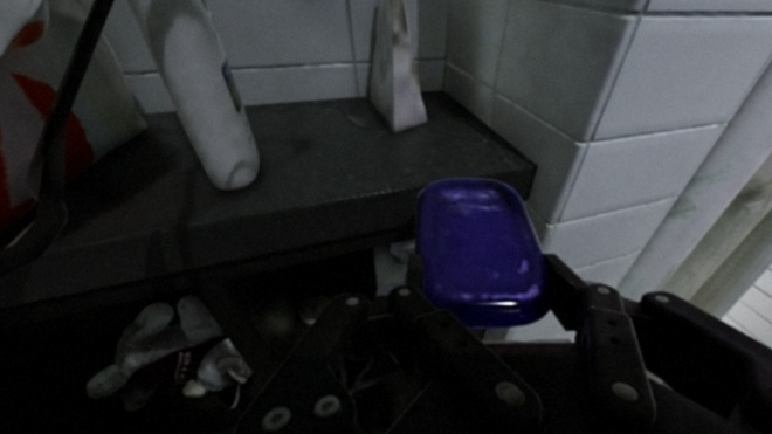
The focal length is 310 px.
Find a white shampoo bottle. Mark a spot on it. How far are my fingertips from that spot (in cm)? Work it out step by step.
Where the fingertips would meet: pixel (480, 267), depth ≈ 16.9 cm
White shampoo bottle: pixel (183, 39), depth ≈ 16.4 cm
Forward = object depth - fingertip depth = 16.4 - 16.9 = -0.5 cm
Right of the fingertips ≈ -15.5 cm
Down from the fingertips ≈ -11.9 cm
Straight-line distance = √(forward² + right² + down²) = √((-0.5)² + (-15.5)² + (-11.9)²) = 19.5 cm
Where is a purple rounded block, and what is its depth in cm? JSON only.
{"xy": [510, 273], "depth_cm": 15.0}
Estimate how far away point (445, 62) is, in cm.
38.7
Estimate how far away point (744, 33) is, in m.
0.206
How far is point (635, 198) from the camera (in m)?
0.287
